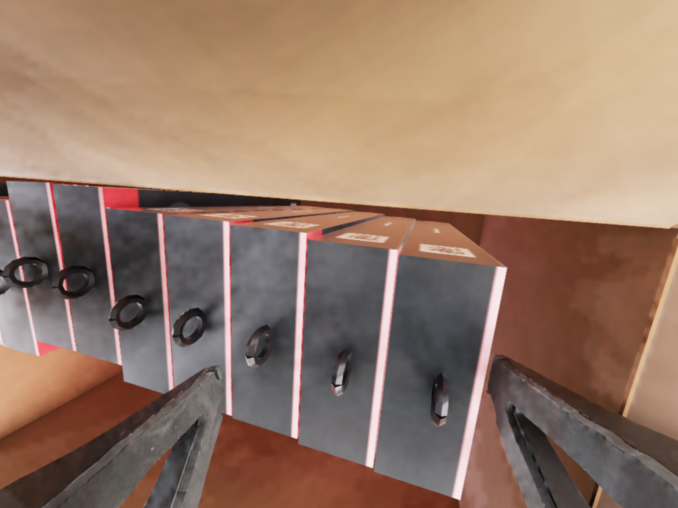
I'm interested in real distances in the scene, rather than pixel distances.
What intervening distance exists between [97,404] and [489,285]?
352mm

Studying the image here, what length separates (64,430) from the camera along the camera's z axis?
232 millimetres

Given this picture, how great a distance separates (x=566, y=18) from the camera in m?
0.02

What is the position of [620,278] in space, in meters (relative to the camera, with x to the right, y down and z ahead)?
(0.072, 0.006, 0.070)

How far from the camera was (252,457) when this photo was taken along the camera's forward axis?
0.717 feet

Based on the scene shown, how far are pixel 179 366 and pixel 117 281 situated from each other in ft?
0.14

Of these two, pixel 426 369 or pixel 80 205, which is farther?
pixel 80 205

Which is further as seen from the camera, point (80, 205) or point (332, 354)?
point (80, 205)

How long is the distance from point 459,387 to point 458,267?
3.6cm

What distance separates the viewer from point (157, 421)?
0.06 metres

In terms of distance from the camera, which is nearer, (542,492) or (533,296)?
(542,492)

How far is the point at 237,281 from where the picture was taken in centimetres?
9.6

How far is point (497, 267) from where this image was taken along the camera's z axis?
0.235ft

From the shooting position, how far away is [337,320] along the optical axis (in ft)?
0.29

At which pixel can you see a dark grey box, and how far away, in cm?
(193, 336), 9.9 cm

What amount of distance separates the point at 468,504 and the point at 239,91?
24.2cm

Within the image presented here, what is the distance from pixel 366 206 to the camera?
0.850ft

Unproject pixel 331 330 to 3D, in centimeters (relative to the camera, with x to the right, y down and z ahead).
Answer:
(-0.2, 2.5, 8.9)
